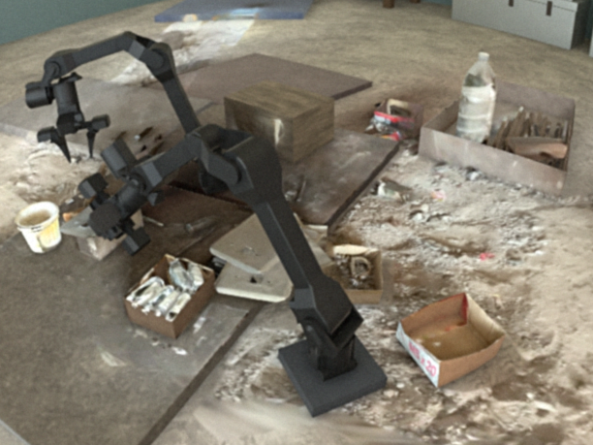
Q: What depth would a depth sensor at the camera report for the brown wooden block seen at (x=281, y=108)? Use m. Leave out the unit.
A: 1.37
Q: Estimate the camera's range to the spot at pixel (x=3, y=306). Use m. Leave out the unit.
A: 0.90
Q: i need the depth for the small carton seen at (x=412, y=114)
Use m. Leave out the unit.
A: 1.71
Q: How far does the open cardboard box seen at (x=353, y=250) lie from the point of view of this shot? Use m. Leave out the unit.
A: 1.09
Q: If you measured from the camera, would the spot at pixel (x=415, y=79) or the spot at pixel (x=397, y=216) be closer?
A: spot at pixel (x=397, y=216)
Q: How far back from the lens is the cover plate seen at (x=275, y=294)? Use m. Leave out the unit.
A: 0.90
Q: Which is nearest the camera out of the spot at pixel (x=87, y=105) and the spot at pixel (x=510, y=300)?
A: spot at pixel (x=510, y=300)
